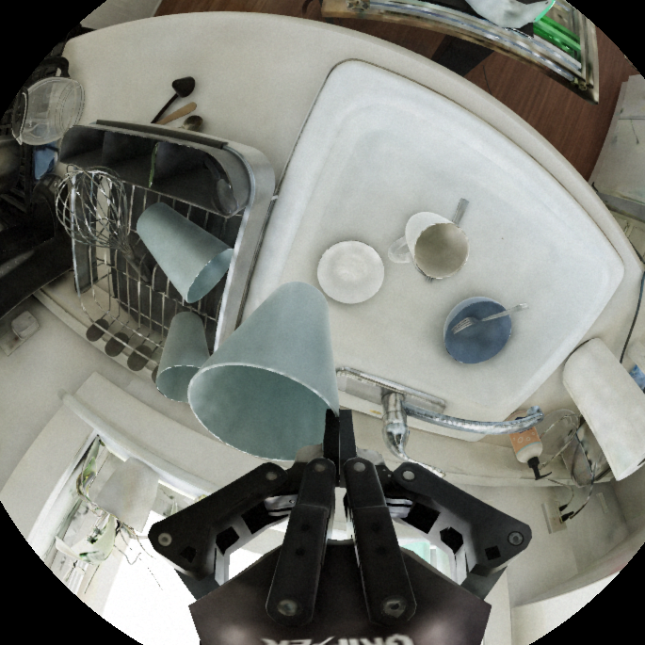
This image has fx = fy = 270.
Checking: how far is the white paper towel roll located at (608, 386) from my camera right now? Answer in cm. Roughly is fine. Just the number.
27

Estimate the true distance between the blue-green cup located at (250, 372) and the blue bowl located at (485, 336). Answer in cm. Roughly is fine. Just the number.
61

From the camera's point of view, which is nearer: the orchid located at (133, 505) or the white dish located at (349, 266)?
orchid

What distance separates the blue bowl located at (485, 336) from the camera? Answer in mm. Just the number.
587

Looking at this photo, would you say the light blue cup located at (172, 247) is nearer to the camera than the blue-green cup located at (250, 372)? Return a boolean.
false

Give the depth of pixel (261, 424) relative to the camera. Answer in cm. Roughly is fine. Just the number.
18

